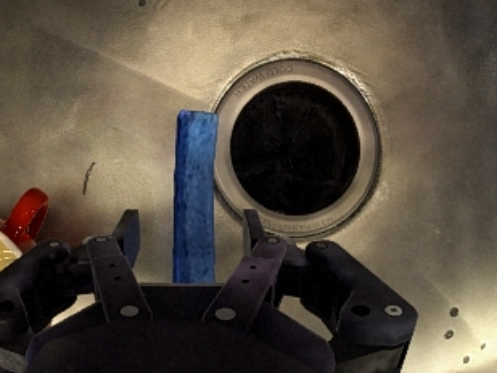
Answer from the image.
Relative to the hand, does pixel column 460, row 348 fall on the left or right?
Right, I think.

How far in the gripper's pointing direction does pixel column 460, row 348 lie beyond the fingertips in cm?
Around 1.4 centimetres forward.

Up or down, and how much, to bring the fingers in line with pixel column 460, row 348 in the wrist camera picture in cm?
Jog 12.1 centimetres down.

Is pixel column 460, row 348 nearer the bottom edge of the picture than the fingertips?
Yes.

